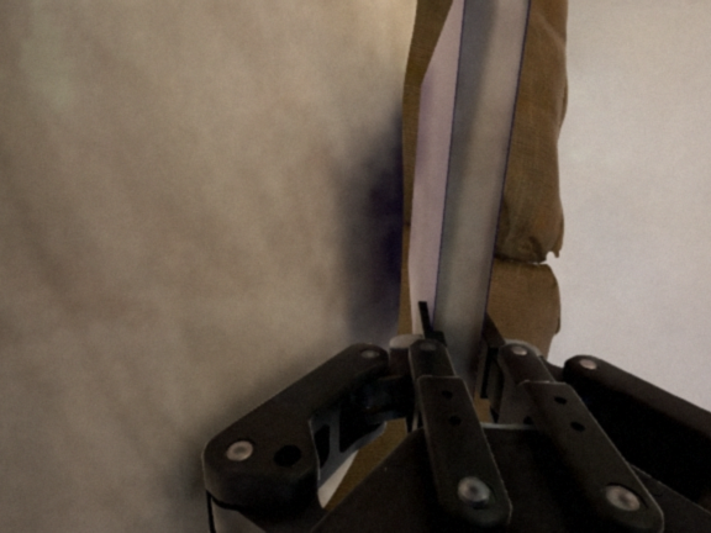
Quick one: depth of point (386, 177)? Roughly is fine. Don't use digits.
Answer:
nineteen centimetres
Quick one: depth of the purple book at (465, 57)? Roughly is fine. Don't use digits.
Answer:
eleven centimetres
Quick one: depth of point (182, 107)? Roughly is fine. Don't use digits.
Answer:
eight centimetres
